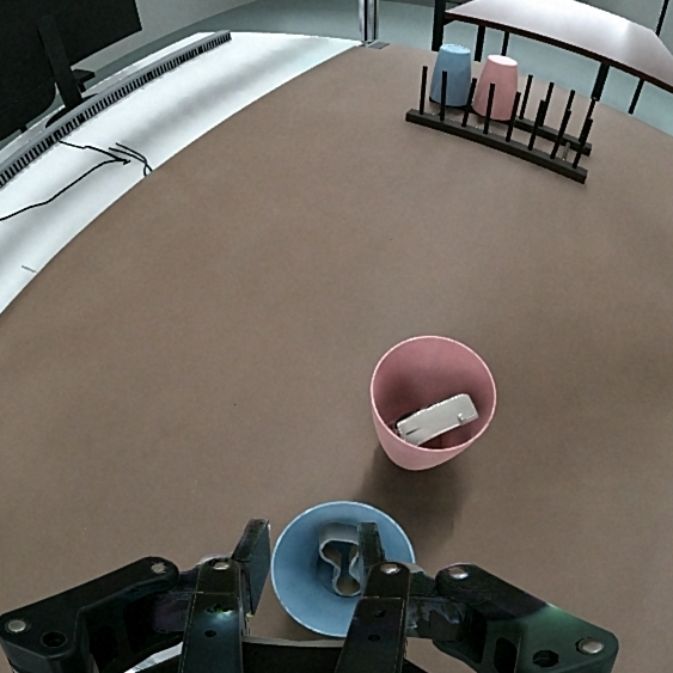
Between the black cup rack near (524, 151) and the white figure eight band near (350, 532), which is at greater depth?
The black cup rack is farther.
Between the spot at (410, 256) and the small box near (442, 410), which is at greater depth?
The spot at (410, 256) is farther.
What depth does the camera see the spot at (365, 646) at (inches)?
Looks like 2.5 inches.
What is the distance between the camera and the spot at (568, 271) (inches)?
The depth is 16.9 inches.
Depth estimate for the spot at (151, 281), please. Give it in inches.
17.7 inches.
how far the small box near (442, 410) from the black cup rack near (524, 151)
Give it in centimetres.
Looks like 50.0 centimetres.
